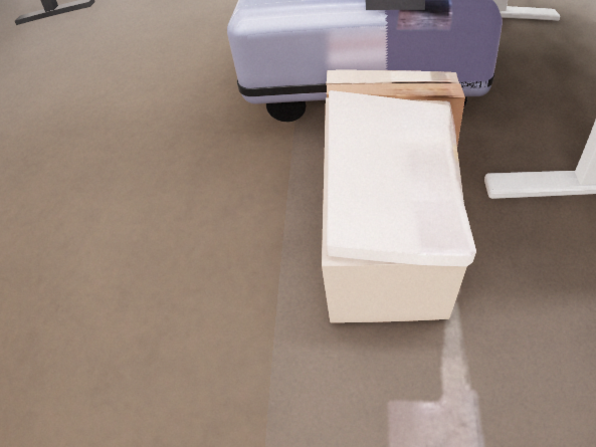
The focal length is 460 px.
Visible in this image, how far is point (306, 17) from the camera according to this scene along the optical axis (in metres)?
1.04

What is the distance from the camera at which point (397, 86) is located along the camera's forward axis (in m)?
1.04

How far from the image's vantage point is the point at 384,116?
935mm

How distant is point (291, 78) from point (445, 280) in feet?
2.23

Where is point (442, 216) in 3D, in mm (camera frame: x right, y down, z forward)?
(247, -10, 756)

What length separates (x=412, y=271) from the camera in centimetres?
76.9

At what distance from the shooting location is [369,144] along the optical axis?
2.910 feet

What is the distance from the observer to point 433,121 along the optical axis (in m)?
0.91

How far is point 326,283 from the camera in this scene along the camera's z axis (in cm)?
81.6

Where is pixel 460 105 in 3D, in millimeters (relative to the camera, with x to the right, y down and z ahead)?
(386, -275, 1012)

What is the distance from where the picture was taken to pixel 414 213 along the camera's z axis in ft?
2.52

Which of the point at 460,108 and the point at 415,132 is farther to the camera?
the point at 460,108

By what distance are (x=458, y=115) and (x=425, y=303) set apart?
473mm

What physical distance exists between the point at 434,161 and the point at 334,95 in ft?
0.96

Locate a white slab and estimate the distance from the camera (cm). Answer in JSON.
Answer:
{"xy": [393, 186], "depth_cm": 81.2}

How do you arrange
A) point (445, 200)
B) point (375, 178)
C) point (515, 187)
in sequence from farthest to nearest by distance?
point (515, 187), point (375, 178), point (445, 200)

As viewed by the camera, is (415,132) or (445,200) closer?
(445,200)

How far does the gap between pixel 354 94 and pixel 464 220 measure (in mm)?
409
